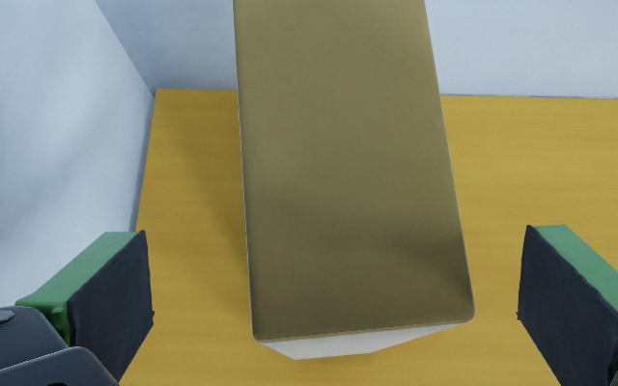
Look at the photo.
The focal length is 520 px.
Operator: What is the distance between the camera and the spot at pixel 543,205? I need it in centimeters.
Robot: roughly 33.6cm
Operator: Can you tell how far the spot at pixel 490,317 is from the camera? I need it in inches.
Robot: roughly 12.3in
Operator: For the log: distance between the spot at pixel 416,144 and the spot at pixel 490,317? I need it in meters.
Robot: roughly 0.222m
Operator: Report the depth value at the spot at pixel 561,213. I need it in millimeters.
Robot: roughly 334mm
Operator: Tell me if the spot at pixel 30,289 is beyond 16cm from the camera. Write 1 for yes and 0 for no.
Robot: 1
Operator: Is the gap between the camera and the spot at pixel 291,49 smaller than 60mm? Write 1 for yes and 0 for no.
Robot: 0
